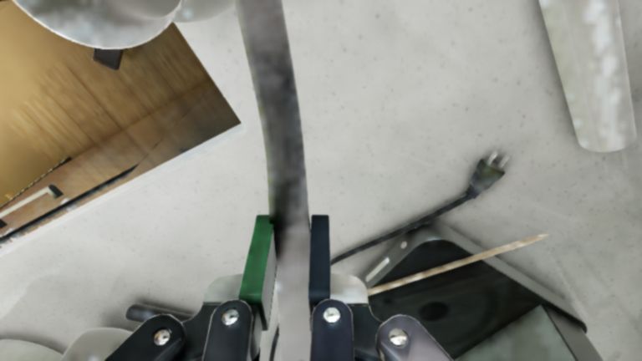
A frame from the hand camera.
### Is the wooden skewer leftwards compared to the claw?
No.

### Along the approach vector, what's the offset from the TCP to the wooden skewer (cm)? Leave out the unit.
12.2

